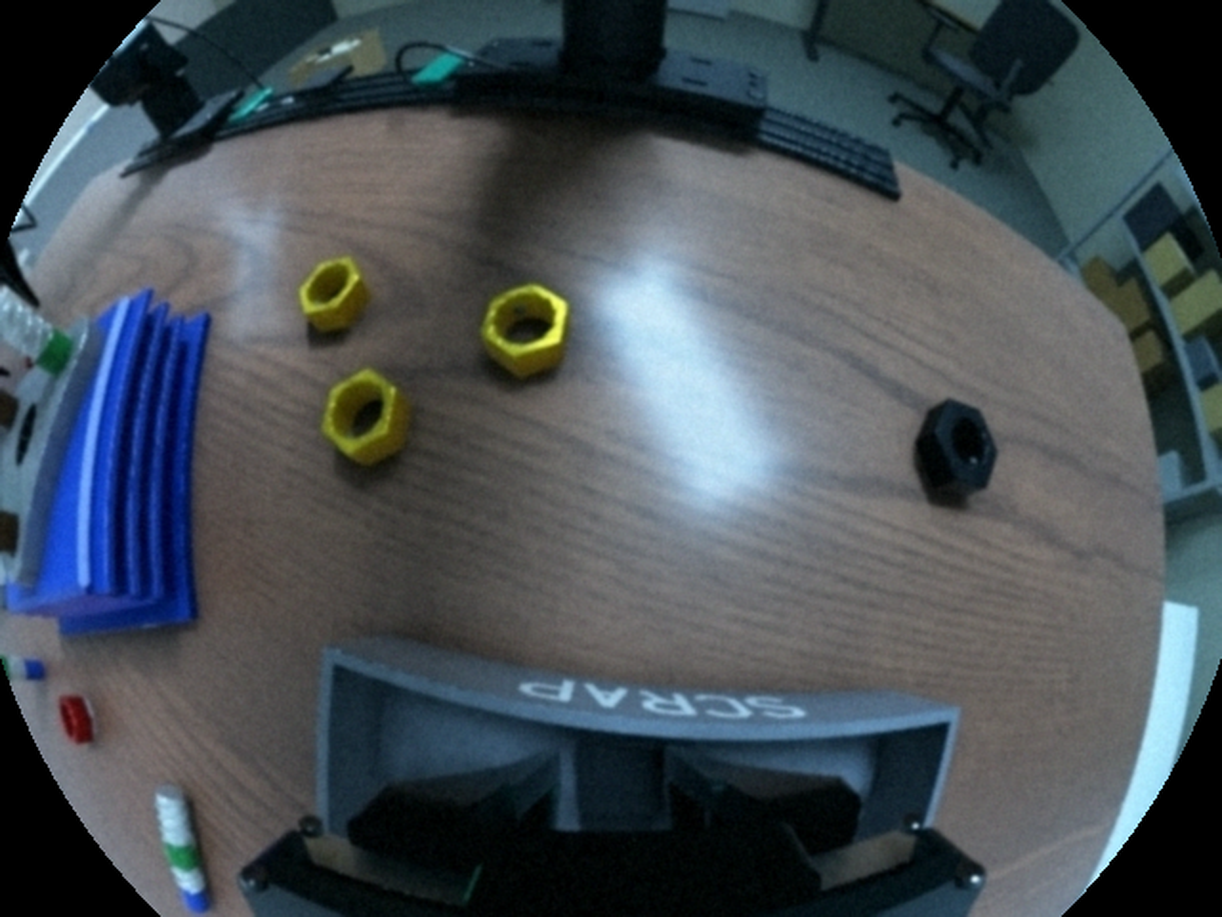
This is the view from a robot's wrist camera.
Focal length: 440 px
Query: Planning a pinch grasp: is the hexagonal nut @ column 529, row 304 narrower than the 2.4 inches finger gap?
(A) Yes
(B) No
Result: A
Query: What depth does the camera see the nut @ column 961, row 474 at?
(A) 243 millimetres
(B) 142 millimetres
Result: B
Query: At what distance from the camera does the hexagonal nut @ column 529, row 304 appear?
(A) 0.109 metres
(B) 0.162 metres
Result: B
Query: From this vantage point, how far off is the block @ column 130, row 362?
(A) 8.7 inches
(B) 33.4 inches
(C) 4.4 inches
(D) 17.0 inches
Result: C
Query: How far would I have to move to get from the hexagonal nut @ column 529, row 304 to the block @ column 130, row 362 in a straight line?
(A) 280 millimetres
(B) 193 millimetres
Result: B
